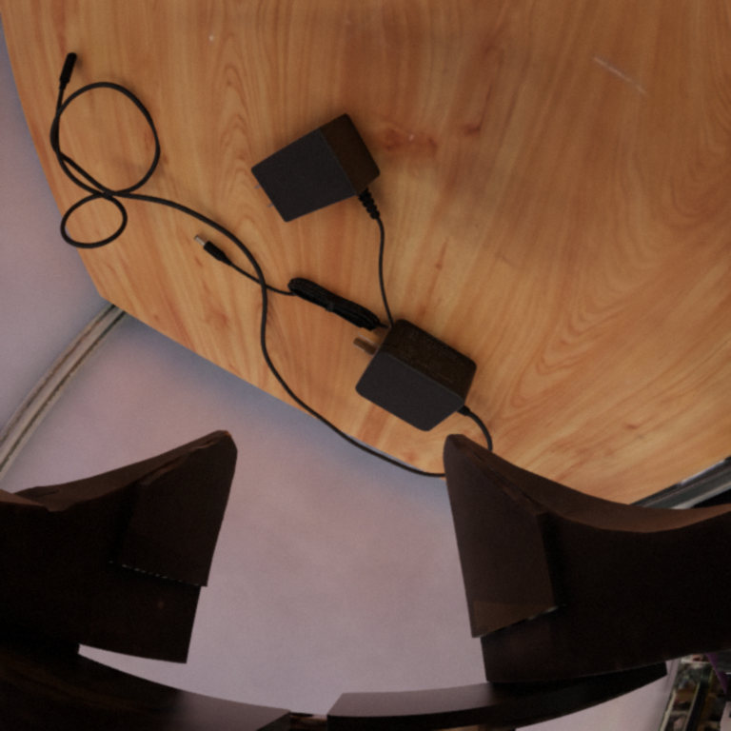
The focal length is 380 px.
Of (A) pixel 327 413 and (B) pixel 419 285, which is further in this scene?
(A) pixel 327 413

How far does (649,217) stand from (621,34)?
0.247 feet

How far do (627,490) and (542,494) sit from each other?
0.29 metres

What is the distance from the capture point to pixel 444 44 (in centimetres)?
10.5

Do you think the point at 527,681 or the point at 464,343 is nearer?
the point at 527,681

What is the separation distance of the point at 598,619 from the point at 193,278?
35.1 centimetres

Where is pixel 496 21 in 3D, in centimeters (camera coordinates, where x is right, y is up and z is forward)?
(4.7, 12.3, 9.0)

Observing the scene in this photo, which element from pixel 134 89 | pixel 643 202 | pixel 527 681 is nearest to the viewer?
pixel 527 681

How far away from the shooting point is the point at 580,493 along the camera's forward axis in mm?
63

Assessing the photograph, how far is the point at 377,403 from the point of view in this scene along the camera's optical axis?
0.27 metres

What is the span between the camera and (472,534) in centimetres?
9.1

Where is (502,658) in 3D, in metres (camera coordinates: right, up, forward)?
(0.033, -0.070, 0.068)

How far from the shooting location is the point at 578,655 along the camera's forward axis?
40mm

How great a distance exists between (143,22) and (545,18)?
0.693ft

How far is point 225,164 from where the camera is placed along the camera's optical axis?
7.75 inches

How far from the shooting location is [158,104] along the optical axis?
174 mm

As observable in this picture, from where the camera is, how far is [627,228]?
0.417 feet
